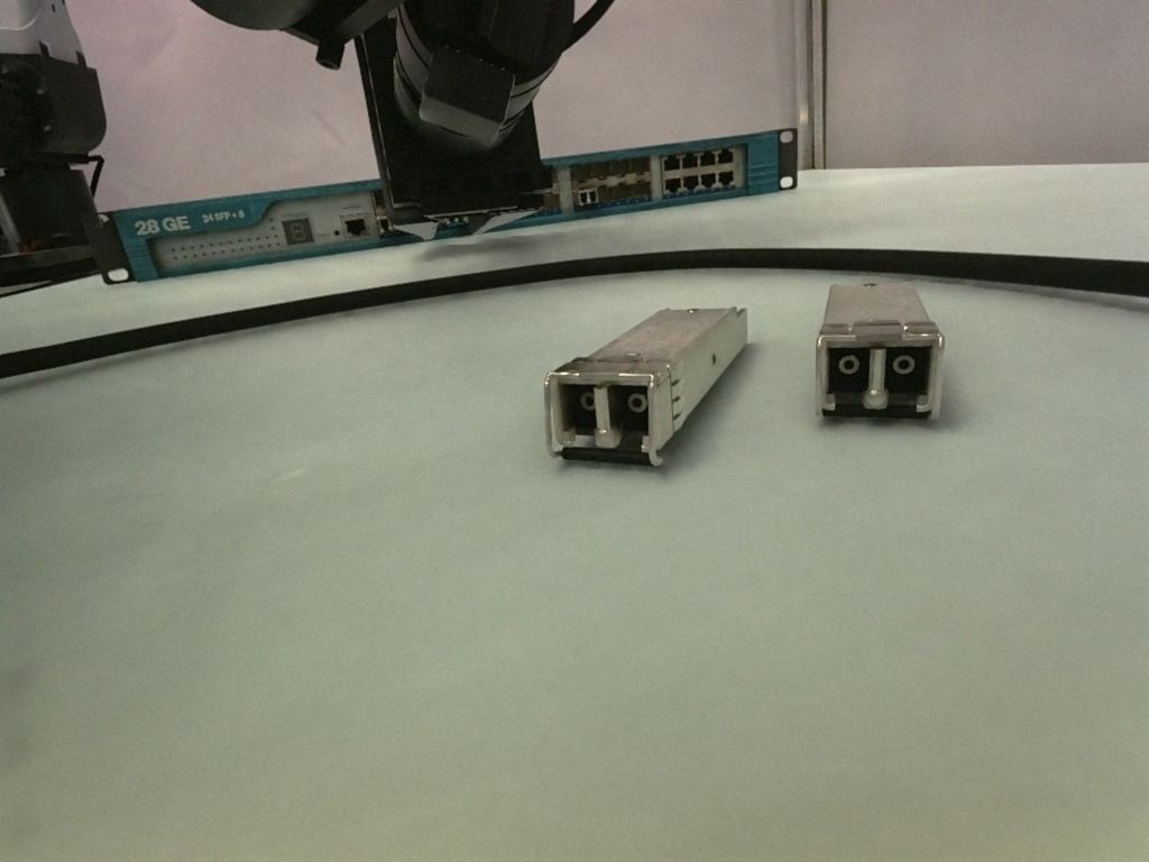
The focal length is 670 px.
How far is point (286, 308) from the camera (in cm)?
20.5
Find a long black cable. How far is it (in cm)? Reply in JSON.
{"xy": [1011, 271], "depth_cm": 13.8}
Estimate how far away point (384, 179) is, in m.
0.333
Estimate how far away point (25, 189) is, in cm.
53.3
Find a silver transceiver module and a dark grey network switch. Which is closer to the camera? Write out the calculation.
Silver transceiver module: pixel (866, 361), depth: about 8.5 cm
Dark grey network switch: pixel (291, 234), depth: about 42.9 cm
Compare the depths: 8.5 < 42.9
Closer to the camera: silver transceiver module
